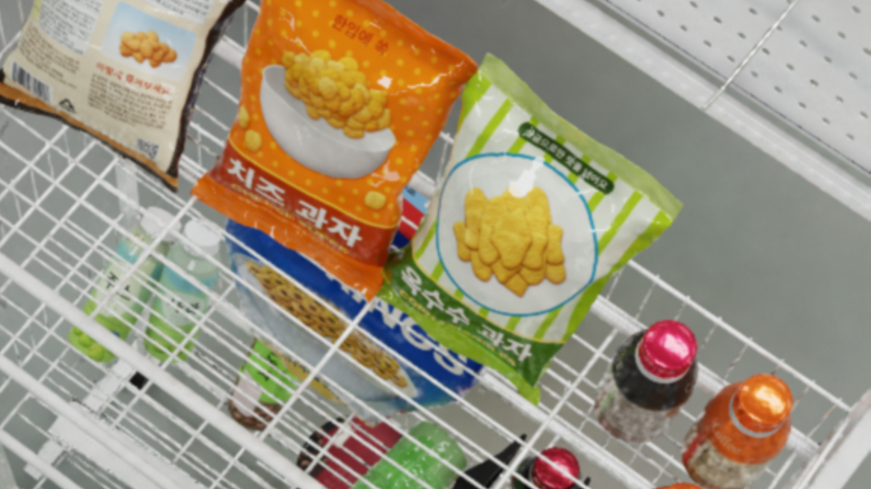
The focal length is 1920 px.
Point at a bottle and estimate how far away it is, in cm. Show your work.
Position in the image: (651, 402)
Opposite edges: (611, 359), (686, 402)
Size in pixels = √((686 - 611)² + (402 - 359)²) = 86 px
Physical size ≈ 6.1 cm
Distance = focal length · physical size / size in pixels = 1920 · 6.1 / 86 = 136.2 cm
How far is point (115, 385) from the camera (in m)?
2.27
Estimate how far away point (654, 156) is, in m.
2.52
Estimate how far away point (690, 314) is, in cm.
245.4
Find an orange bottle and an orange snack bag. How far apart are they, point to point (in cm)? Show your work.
Orange bottle: at (734, 429), depth ≈ 133.4 cm
Orange snack bag: at (340, 175), depth ≈ 139.3 cm
Gap across the image ≈ 32.9 cm
Depth gap = 139.3 - 133.4 = 5.9 cm
Straight-line distance = √(gap across the image² + depth gap²) = √(32.9² + 5.9²) = 33.4 cm
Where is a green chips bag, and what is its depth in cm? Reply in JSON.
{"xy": [513, 221], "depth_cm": 133.6}
